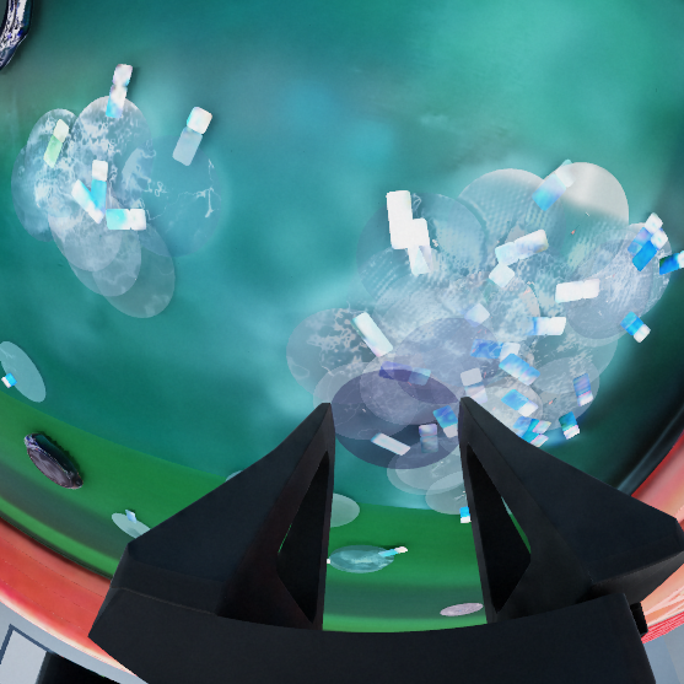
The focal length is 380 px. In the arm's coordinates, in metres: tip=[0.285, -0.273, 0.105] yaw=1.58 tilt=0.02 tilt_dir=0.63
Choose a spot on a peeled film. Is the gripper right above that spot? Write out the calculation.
Peeled film: at (102, 120)
Spot straight below the gripper: (392, 361)
Gap right in the picture ≈ -0.101 m
Gap up in the picture ≈ 0.099 m
Picture right, in the arm's axes = (cos(yaw), sin(yaw)) = (cos(1.58), sin(1.58)) = (-0.009, 1.000)
Picture up, in the arm's axes = (-sin(yaw), cos(yaw)) = (-1.000, -0.009)
Move = gap right × picture right + gap up × picture up = -0.101 × (-0.009, 1.000) + 0.099 × (-1.000, -0.009) = (-0.098, -0.102) m
Target = tip + move = (0.285, -0.273) + (-0.098, -0.102) = (0.187, -0.375) m
Distance to move = √((-0.098)² + (-0.102)²) = 0.141 m
Lined up (within 0.02 m)? 0.141 ≥ 0.02, so no
